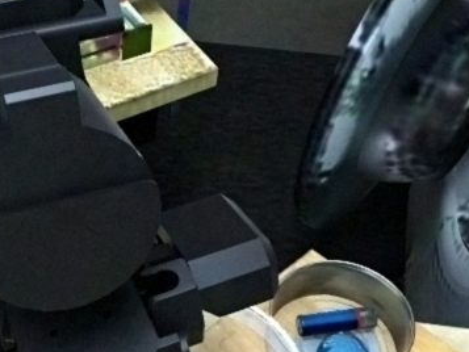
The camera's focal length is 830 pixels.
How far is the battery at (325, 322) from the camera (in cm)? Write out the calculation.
Physical span ≈ 5.1 cm
Opposite edges: (297, 326), (376, 316)
Span in pixels = √((376 − 297)² + (326 − 316)²) = 80 px
Depth = focal length × physical span ÷ span in pixels = 830 × 5.1 ÷ 80 = 52.9 cm
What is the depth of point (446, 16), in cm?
112.4
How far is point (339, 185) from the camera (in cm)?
123.4
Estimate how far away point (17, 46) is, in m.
0.245
